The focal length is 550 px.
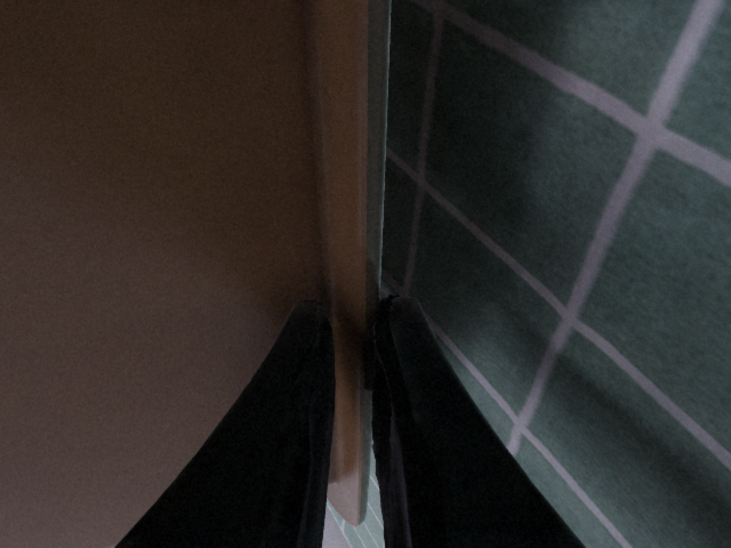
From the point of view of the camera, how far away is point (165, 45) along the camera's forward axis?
0.054m

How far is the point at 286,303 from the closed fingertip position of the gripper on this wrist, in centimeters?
1.4

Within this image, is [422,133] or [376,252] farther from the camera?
[422,133]

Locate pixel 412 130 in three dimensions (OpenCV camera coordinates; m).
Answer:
(0.011, -0.032, 0.124)

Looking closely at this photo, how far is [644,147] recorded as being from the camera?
0.075 metres

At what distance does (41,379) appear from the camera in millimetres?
82

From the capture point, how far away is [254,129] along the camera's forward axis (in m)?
0.064

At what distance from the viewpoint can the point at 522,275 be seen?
110 millimetres

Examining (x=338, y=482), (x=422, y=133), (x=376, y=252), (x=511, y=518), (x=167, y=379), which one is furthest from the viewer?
(x=338, y=482)

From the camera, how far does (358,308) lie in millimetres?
77

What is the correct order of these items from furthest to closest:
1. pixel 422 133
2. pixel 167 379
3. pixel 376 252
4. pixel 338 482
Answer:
pixel 338 482 > pixel 422 133 > pixel 167 379 > pixel 376 252

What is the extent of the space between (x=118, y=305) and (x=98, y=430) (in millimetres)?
33

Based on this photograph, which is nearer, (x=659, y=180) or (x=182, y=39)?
(x=182, y=39)

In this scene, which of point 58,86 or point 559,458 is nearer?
point 58,86

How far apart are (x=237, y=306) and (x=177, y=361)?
0.049ft

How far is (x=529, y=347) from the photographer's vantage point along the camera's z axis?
0.116 meters

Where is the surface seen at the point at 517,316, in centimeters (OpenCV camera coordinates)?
(3.2, 0.9, 11.6)

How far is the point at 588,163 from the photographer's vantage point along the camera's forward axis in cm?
8.4

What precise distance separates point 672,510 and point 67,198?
0.107 m

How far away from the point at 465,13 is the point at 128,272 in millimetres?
70

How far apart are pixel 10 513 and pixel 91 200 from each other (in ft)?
0.254

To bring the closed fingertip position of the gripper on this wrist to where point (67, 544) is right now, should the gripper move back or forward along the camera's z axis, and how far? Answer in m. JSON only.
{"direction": "forward", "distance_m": 0.035}

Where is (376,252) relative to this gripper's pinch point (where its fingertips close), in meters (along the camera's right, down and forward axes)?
(0.002, -0.013, -0.020)

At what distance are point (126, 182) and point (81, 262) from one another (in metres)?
0.013

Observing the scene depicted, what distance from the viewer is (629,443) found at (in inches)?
3.94

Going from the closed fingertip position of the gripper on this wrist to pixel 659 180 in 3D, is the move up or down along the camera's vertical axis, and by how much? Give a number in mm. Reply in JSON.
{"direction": "up", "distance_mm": 23}

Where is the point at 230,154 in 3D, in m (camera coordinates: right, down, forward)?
(-0.016, -0.014, 0.066)
